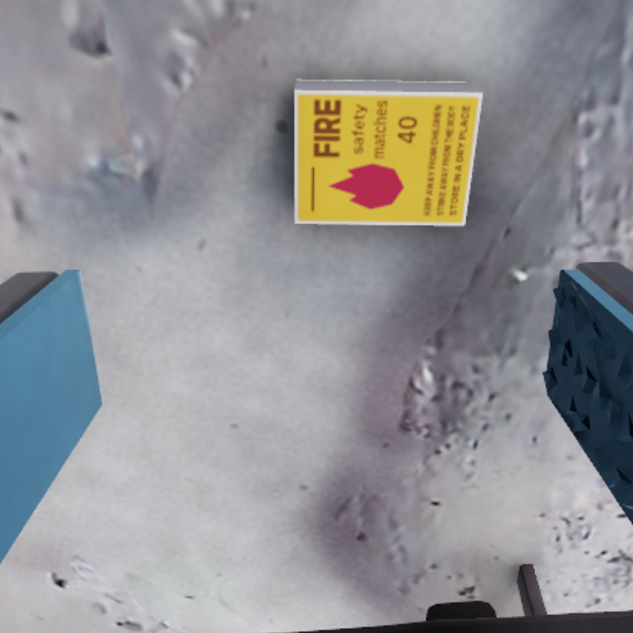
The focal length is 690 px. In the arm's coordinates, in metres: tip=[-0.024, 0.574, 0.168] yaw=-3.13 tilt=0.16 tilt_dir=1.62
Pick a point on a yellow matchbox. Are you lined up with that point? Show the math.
Yellow matchbox: at (374, 127)
Going straight down, the gripper lands at: (317, 134)
Error right in the image ≈ 0.016 m
Error up in the image ≈ 0.001 m
Image right, in the arm's axes = (cos(yaw), sin(yaw)) = (cos(-3.13), sin(-3.13)) = (-1.000, -0.012)
Image up, in the arm's axes = (-sin(yaw), cos(yaw)) = (0.012, -1.000)
Move = error right × image right + error up × image up = 0.016 × (-1.000, -0.012) + 0.001 × (0.012, -1.000) = (-0.016, -0.001) m
Goal = tip + move = (-0.024, 0.574) + (-0.016, -0.001) = (-0.040, 0.573) m
Length of the move = √((-0.016)² + (-0.001)²) = 0.016 m
Lined up (within 0.02 m)? 0.016 < 0.02, so yes
